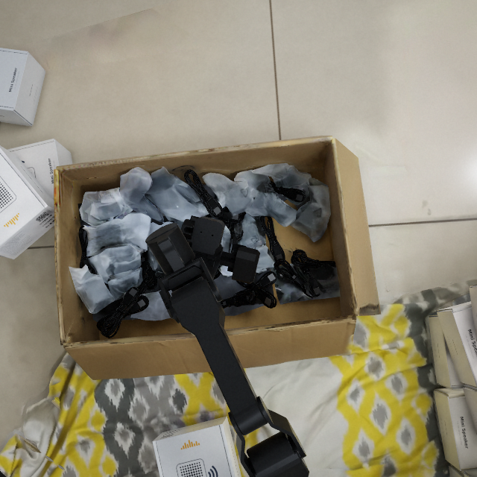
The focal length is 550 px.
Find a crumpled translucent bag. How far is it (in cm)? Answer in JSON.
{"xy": [127, 233], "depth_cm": 102.0}
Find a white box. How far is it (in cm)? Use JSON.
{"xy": [463, 440], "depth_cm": 93.9}
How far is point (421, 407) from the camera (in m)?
1.033
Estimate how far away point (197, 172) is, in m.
1.052
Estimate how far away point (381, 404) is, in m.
1.038
